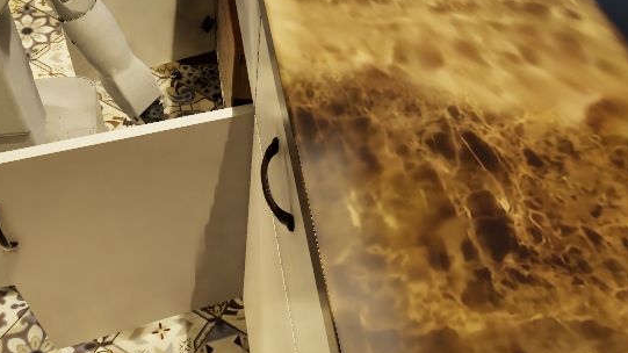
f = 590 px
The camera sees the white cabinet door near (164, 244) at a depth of 44.1 inches.
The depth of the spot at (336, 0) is 28.4 inches.
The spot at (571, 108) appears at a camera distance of 26.0 inches.
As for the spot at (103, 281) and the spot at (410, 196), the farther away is the spot at (103, 281).
